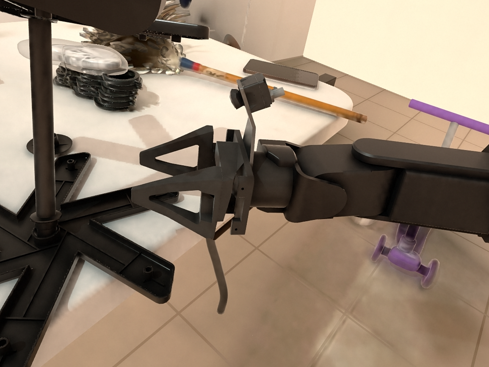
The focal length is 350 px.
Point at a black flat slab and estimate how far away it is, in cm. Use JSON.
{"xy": [289, 72], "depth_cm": 80.7}
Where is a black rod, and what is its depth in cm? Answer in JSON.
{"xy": [39, 72], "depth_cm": 27.6}
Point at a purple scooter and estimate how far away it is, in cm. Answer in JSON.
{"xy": [407, 256], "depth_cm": 125.8}
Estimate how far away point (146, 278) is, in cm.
30.2
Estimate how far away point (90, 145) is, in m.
0.459
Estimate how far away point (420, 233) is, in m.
1.459
